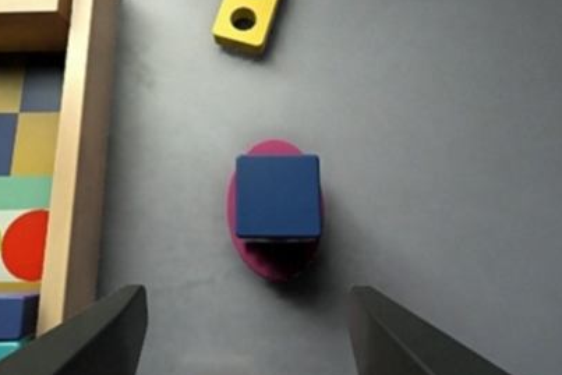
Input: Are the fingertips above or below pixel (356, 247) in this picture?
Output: The fingertips appear below pixel (356, 247) in the picture.
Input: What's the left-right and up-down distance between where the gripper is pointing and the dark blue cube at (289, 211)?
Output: Correction is 0.013 m to the right and 0.005 m up.
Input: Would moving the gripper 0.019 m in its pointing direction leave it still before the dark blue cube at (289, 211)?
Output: Yes.
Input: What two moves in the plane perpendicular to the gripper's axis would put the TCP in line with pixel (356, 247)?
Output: Aligning the claw with pixel (356, 247) in the gripper frame takes 0.047 m to the right and 0.026 m down.
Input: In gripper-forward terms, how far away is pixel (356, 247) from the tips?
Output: Looks like 0.081 m.
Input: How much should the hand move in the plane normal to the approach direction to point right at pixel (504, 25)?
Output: About 0.130 m to the right and 0.073 m up.
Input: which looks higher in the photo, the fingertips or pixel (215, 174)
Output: Pixel (215, 174) is higher in the photo.
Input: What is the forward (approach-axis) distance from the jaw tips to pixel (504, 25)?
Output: Roughly 0.134 m.
